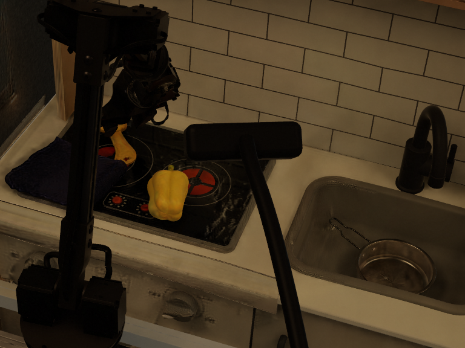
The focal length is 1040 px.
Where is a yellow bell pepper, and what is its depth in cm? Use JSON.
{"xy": [171, 201], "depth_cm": 121.7}
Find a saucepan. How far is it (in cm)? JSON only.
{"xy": [415, 277], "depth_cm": 129.3}
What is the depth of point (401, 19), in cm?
121.6
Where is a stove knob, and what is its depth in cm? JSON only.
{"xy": [181, 309], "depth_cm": 121.0}
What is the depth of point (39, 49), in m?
1.688
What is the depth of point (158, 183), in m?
1.228
